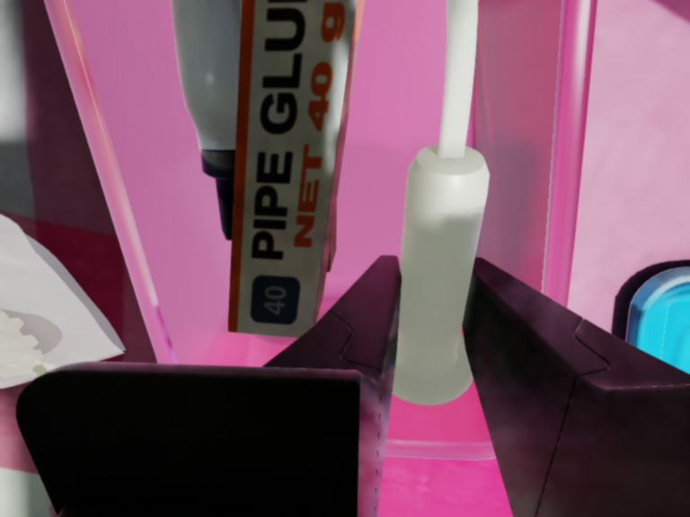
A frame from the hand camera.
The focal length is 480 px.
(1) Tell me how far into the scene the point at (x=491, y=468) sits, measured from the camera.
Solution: 24.4 centimeters.
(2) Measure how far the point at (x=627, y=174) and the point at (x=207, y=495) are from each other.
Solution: 18.7 centimeters.
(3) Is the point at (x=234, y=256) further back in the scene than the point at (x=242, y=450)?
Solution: Yes.
